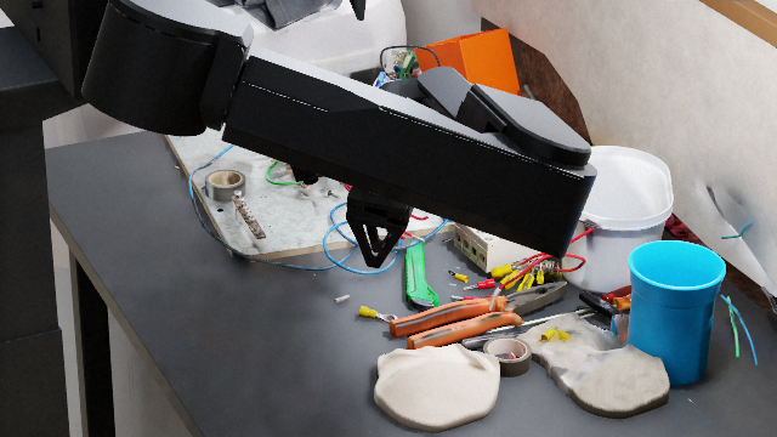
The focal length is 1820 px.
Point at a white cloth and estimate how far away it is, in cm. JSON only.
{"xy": [431, 385], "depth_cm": 190.2}
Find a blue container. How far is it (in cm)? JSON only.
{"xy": [676, 335], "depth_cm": 192.5}
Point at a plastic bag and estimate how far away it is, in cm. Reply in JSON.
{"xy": [568, 340], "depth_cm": 199.4}
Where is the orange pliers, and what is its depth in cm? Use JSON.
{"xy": [514, 304], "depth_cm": 206.7}
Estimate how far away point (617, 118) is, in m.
2.288
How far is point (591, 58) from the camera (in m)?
2.317
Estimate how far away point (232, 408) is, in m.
1.907
